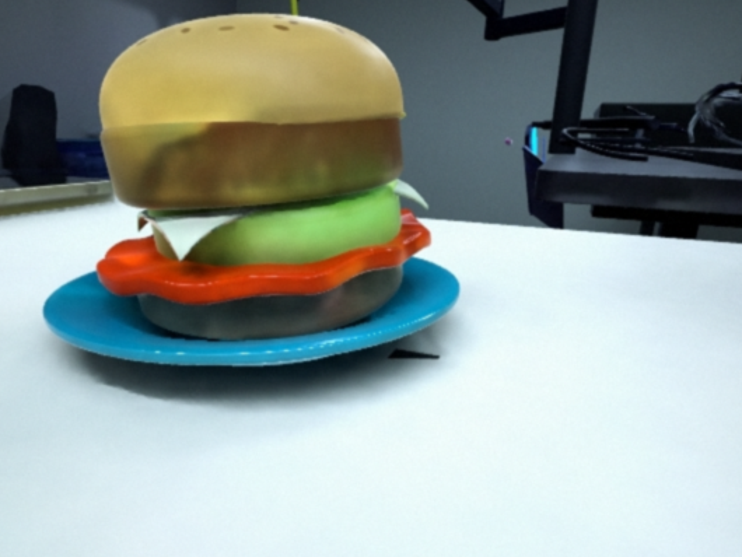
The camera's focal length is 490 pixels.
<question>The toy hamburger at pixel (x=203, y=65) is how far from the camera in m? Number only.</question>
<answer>0.085</answer>
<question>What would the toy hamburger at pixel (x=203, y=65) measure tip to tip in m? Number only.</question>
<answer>0.056</answer>
